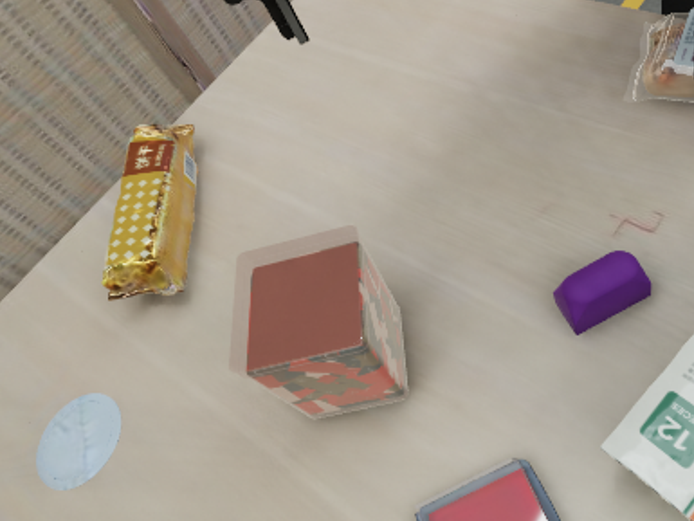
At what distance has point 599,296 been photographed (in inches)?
17.23

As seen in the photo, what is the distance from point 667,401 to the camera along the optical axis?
0.373 meters

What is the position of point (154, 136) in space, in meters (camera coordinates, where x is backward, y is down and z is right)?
(-0.668, -0.124, -0.187)

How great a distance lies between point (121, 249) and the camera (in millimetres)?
599

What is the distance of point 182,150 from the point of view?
2.222ft

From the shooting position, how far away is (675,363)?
384mm

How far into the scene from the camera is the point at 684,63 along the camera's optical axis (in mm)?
490

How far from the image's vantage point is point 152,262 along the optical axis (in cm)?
59.0

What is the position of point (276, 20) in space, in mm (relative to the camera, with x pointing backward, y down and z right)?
(-383, -141, -41)

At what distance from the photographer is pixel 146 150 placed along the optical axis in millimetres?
658

